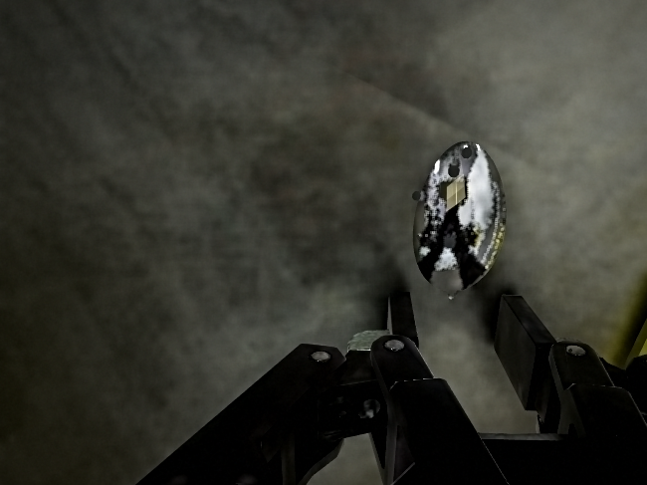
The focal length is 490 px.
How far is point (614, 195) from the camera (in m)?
0.162
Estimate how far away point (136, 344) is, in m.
0.155
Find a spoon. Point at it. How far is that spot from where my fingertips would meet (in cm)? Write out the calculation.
Where the fingertips would meet: pixel (450, 315), depth ≈ 17.1 cm
Spoon: pixel (446, 216), depth ≈ 15.2 cm
Forward = object depth − fingertip depth = 15.2 − 17.1 = -1.9 cm
Right of the fingertips ≈ -0.4 cm
Down from the fingertips ≈ -3.3 cm
Straight-line distance = √(forward² + right² + down²) = √((-1.9)² + (-0.4)² + (-3.3)²) = 3.8 cm
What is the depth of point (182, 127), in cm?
13.7
